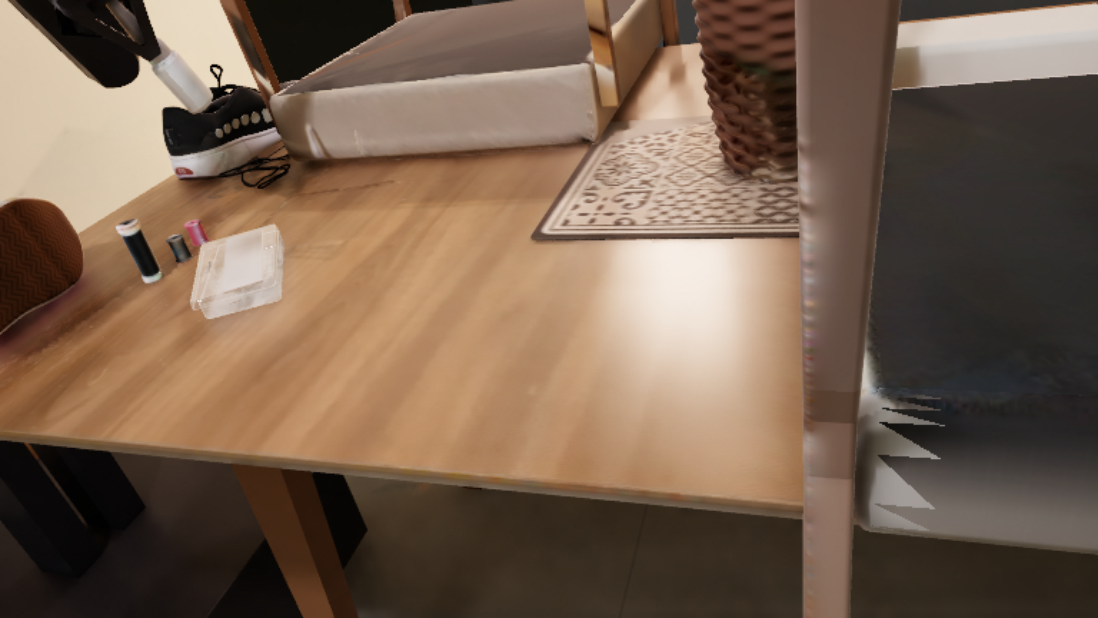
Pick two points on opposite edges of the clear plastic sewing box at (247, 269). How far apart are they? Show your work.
Physical size ≈ 8.1 cm
Edges: (193, 285), (282, 260)
Apparent size = √((282 - 193)² + (285 - 260)²) = 92 px
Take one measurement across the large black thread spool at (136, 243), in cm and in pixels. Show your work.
Physical size ≈ 6.5 cm
Edges: (125, 220), (155, 281)
Apparent size = √((155 - 125)² + (281 - 220)²) = 68 px
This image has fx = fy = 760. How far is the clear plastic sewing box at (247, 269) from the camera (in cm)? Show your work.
Distance from the camera = focal length × physical size / apparent size = 760 × 8.1 / 92 = 66.9 cm
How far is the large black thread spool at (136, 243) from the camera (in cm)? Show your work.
Distance from the camera = focal length × physical size / apparent size = 760 × 6.5 / 68 = 72.6 cm
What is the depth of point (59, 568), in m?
1.152
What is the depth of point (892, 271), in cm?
38.7
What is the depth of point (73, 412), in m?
0.581
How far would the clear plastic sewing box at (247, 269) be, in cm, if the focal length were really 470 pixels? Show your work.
Distance from the camera = focal length × physical size / apparent size = 470 × 8.1 / 92 = 41.4 cm
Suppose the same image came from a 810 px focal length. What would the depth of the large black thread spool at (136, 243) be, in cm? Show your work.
Distance from the camera = focal length × physical size / apparent size = 810 × 6.5 / 68 = 77.4 cm
